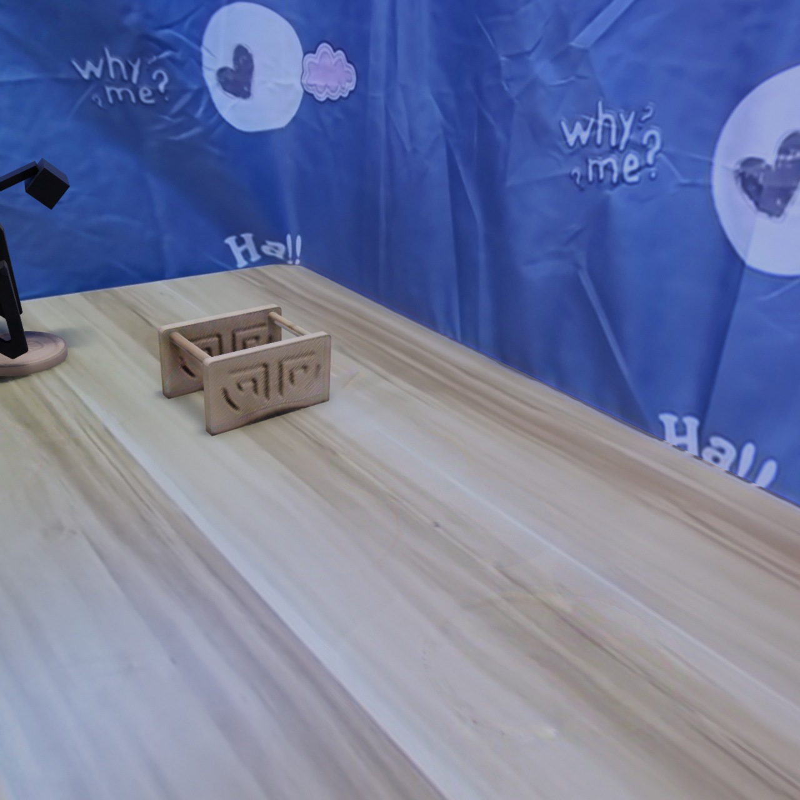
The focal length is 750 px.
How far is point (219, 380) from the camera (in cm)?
54.3
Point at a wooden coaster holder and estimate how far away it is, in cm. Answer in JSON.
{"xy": [231, 361], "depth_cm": 54.4}
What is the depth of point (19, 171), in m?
0.588
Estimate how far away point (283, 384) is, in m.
0.584
